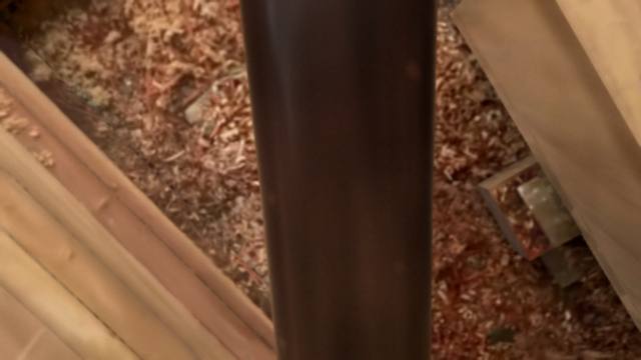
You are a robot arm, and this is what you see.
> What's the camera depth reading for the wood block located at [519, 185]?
About 14.8 in
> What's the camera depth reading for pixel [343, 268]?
About 2.5 in
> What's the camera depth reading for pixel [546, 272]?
About 16.9 in
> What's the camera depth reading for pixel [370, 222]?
About 2.5 in
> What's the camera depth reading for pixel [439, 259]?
About 17.0 in
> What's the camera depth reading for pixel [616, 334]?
About 17.3 in
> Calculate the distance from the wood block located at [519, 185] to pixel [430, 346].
About 13.6 in
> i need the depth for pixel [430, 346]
About 2.8 in
